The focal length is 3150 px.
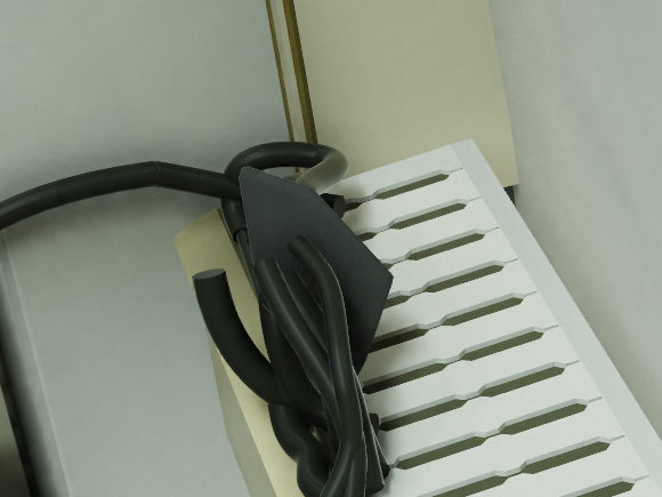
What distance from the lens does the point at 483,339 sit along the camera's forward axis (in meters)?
0.552

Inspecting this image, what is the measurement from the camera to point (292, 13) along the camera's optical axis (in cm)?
59.3

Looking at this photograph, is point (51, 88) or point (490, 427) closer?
point (490, 427)

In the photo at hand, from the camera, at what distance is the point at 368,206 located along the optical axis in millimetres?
601

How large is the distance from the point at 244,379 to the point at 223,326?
11 millimetres

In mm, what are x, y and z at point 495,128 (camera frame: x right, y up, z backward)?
(32, 23, -615)

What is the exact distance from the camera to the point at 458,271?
0.573 meters

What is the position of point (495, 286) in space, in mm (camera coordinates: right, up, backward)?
(30, -7, -566)

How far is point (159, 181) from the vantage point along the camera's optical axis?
593 mm

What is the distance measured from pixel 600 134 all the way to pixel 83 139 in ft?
0.365

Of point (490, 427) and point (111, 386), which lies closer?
point (490, 427)

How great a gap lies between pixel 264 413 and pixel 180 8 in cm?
8.7

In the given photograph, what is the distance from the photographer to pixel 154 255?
2.004 feet

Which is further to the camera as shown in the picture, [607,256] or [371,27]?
[371,27]

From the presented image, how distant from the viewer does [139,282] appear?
0.612 m

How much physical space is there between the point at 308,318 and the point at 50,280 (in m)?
0.097

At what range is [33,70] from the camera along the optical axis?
1.919ft

